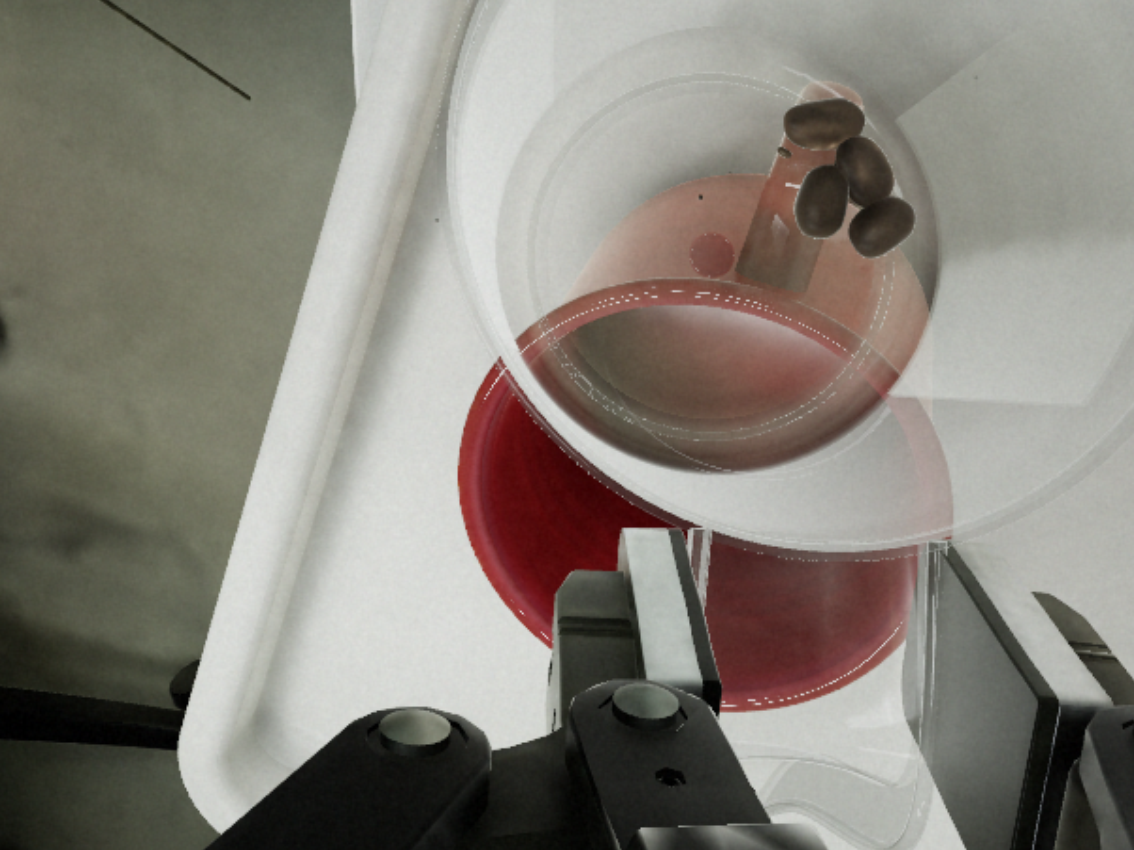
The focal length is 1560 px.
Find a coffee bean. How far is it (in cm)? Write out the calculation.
Position in the image: (826, 123)
Edges: (784, 124), (864, 124)
Size in the image = 864 - 784 = 80 px
Actual size ~ 1.2 cm
Distance = focal length * actual size / size in the image = 1560 * 1.2 / 80 = 23.4 cm
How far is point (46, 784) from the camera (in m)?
1.586
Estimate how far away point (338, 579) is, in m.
0.419
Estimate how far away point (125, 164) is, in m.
1.232
